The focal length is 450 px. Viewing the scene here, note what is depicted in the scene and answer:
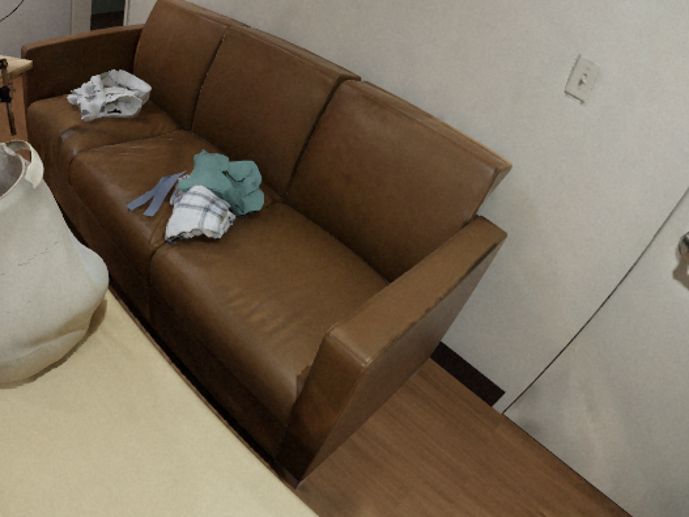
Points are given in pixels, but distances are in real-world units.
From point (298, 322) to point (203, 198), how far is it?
16.80 inches

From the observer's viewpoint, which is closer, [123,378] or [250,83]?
[123,378]

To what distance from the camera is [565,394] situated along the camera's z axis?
1.366m

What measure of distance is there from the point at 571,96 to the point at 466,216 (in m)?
0.445

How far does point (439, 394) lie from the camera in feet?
5.193

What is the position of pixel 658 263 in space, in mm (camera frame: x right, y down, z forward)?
(867, 7, 1031)

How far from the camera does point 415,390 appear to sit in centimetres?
156.9

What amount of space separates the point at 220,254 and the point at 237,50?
0.852 meters

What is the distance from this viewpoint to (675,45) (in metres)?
0.802

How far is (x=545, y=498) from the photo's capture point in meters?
1.332

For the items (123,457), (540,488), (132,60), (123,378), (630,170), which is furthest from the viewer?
(132,60)

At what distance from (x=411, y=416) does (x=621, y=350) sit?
2.435 feet

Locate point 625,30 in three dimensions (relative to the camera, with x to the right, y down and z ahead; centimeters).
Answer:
(70.2, -57.6, 87.2)

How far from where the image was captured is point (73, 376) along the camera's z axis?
31.23 inches

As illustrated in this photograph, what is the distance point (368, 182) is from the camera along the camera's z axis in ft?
4.243

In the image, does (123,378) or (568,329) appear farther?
(568,329)

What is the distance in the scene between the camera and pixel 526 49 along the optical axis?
1.062 meters
